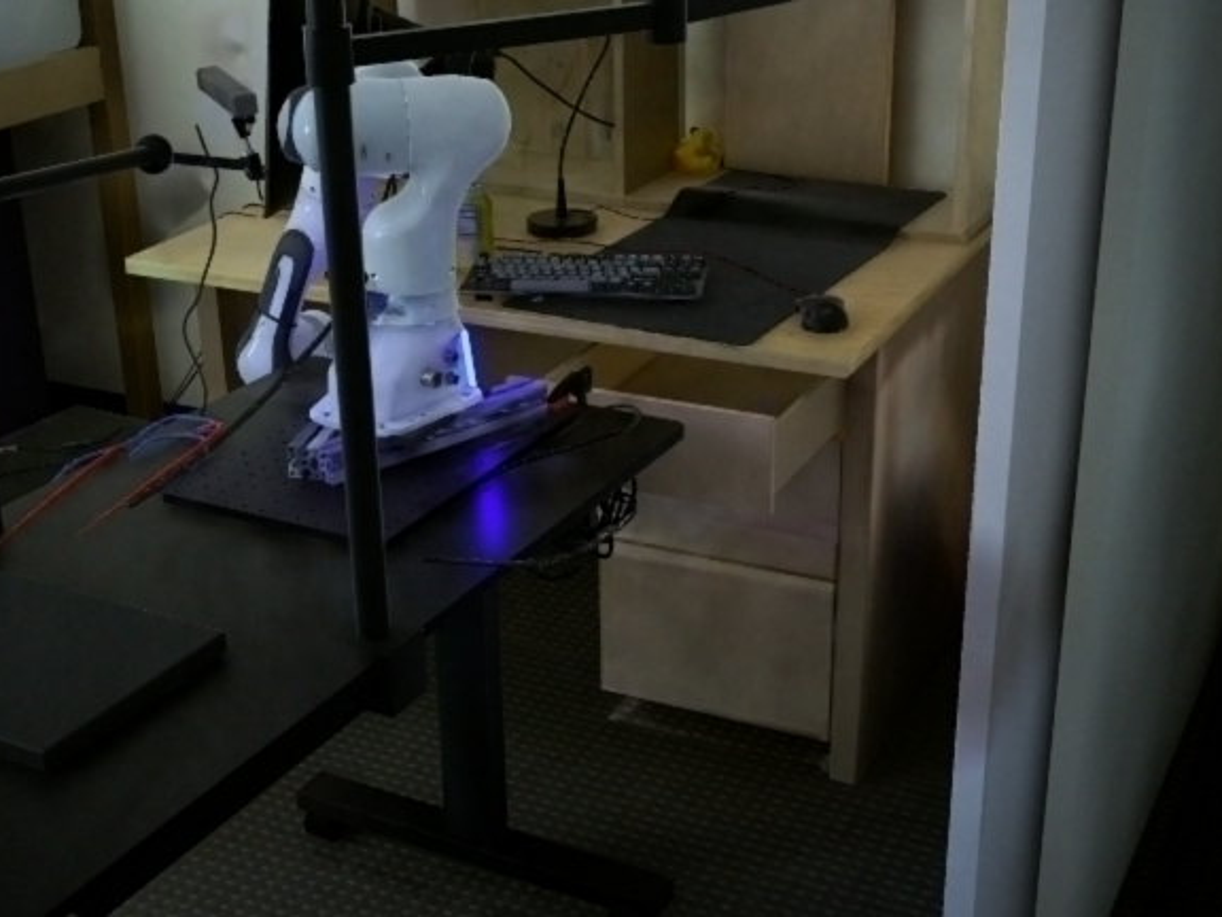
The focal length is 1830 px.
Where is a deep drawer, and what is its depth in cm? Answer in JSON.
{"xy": [758, 656], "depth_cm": 285.8}
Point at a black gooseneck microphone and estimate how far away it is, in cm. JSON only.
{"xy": [559, 221], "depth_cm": 301.4}
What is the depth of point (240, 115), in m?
2.337
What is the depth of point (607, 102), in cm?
337.4
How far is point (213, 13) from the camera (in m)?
3.776
